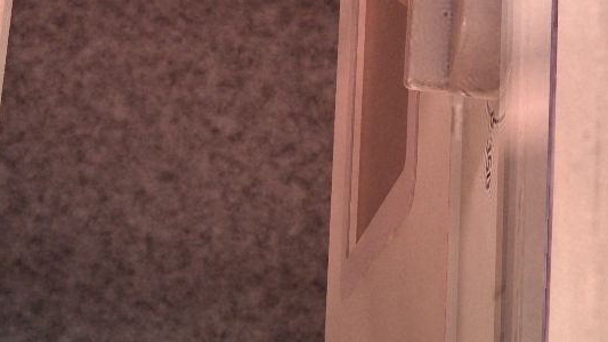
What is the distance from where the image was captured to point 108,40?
107.0 cm

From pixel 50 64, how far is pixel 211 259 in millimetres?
139

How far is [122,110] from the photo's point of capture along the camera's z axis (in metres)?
1.062

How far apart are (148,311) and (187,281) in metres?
0.027

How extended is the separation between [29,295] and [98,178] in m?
0.074

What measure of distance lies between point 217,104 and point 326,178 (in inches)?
2.86

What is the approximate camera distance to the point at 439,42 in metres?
0.475

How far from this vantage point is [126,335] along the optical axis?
3.388 feet

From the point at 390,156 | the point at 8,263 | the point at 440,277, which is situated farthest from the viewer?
the point at 8,263

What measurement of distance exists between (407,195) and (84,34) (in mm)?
504

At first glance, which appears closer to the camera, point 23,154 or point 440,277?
point 440,277

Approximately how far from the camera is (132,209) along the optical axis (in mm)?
1049

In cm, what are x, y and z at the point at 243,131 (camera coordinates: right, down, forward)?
(-3.3, -2.2, 106.6)

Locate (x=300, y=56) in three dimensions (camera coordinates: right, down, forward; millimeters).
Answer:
(-2, -64, 1079)

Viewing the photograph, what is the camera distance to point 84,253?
1041 millimetres

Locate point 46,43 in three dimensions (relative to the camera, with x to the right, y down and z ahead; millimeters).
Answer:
(-142, -70, 1066)

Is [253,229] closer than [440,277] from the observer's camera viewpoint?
No

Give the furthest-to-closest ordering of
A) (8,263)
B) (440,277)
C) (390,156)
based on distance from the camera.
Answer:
(8,263), (390,156), (440,277)

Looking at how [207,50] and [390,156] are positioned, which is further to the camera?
[207,50]

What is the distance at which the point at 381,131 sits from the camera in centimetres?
70.4

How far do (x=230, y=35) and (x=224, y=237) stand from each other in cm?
11.4

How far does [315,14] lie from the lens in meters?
1.086

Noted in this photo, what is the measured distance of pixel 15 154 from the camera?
3.444 ft
